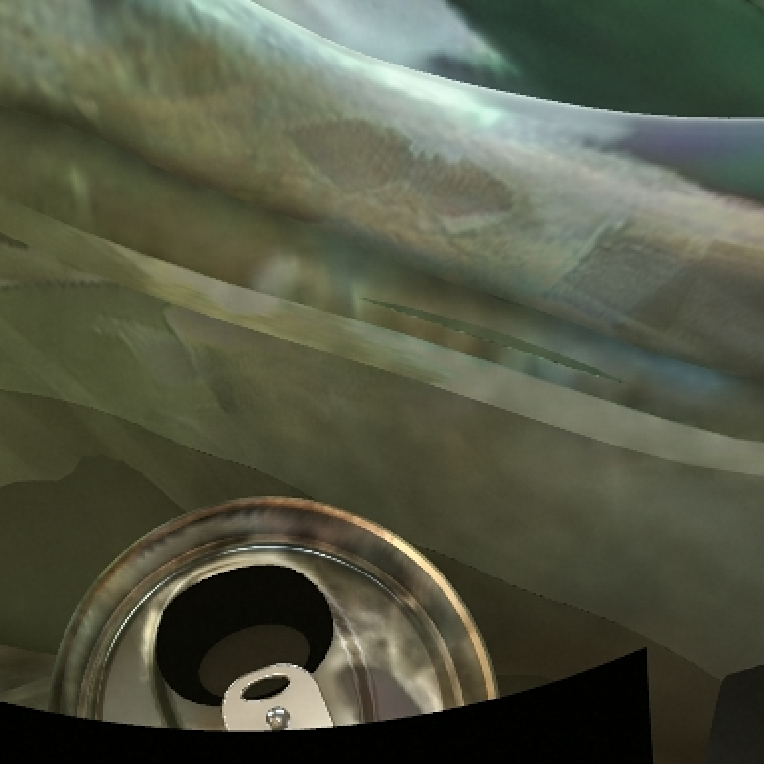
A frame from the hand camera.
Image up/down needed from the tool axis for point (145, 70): up
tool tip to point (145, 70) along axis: 47 millimetres
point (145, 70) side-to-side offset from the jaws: left: 17 millimetres
